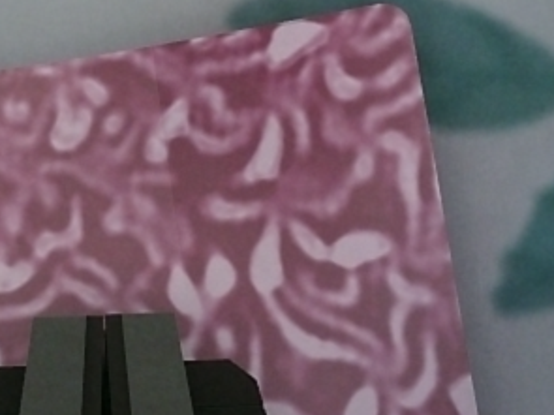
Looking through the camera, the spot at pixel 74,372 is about 0.139 m away.
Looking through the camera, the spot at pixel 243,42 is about 0.187 m away.
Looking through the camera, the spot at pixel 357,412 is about 0.180 m away.
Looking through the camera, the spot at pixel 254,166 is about 0.185 m away.
